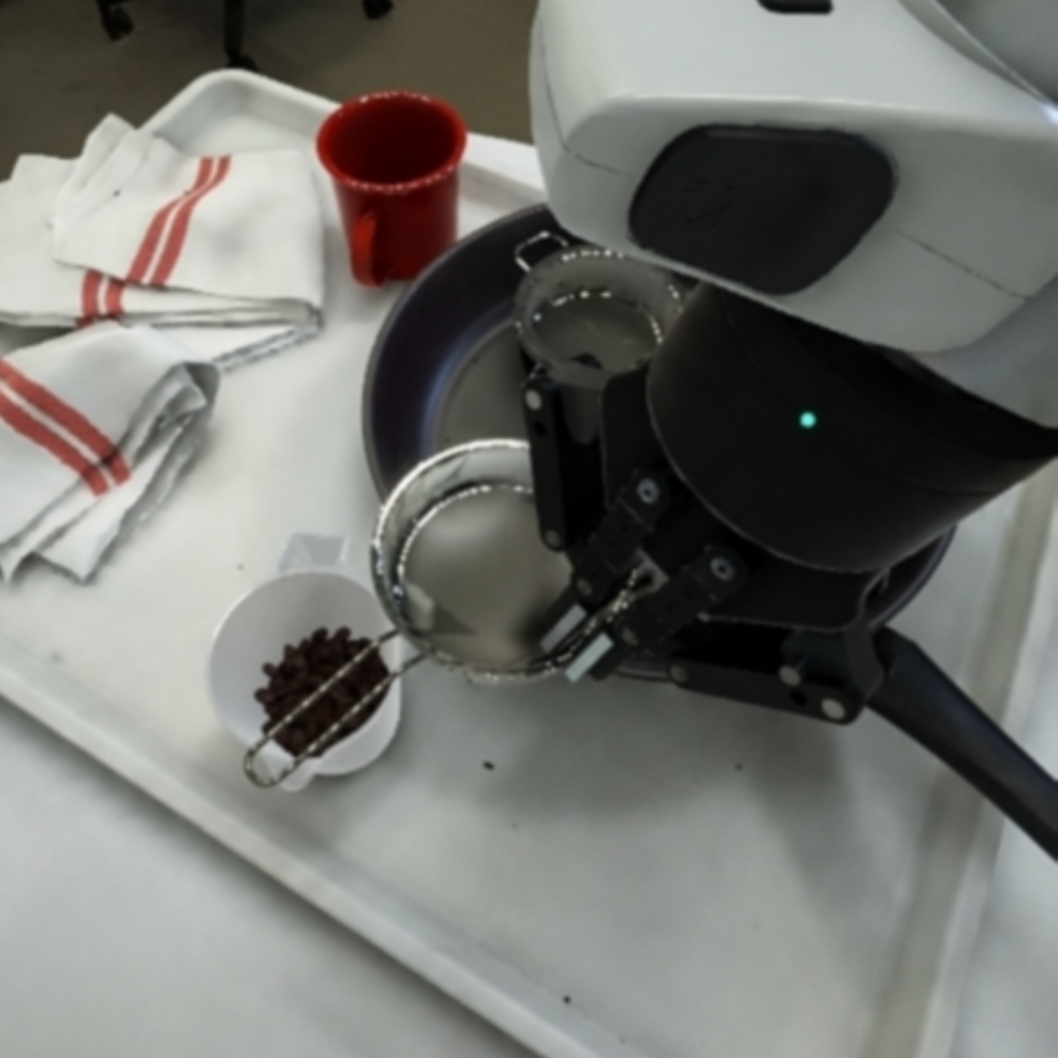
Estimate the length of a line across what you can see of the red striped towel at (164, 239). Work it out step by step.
Actual size ≈ 22.3 cm
Edge pixels: (0, 202), (325, 276)
Apparent size = √((325 − 0)² + (276 − 202)²) = 333 px
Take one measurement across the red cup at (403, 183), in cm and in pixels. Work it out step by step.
Actual size ≈ 7.9 cm
Edge pixels: (336, 203), (459, 167)
Apparent size = √((459 − 336)² + (203 − 167)²) = 128 px
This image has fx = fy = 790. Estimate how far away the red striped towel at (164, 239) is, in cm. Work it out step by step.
Depth = focal length × actual size / apparent size = 790 × 22.3 / 333 = 52.9 cm
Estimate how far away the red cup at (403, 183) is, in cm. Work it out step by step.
Depth = focal length × actual size / apparent size = 790 × 7.9 / 128 = 48.8 cm
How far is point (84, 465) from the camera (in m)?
0.451
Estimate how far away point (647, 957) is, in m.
0.346
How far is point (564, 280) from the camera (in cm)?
49.5
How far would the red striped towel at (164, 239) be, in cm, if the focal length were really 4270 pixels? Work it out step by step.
Depth = focal length × actual size / apparent size = 4270 × 22.3 / 333 = 285.9 cm
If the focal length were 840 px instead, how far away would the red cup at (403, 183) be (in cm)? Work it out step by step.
Depth = focal length × actual size / apparent size = 840 × 7.9 / 128 = 51.8 cm
